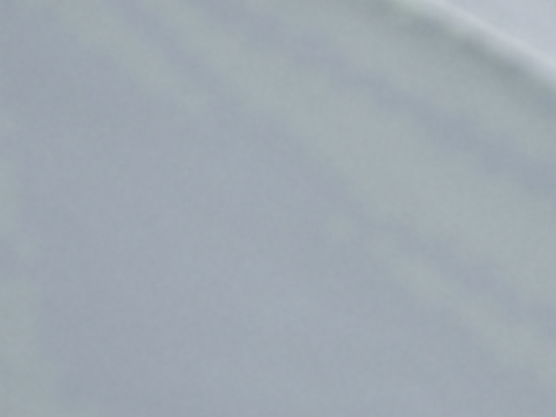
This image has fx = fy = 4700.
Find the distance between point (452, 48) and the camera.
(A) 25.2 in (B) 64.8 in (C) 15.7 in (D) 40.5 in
C
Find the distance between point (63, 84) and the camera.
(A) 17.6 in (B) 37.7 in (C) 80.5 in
A
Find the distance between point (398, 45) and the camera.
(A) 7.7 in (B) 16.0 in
B
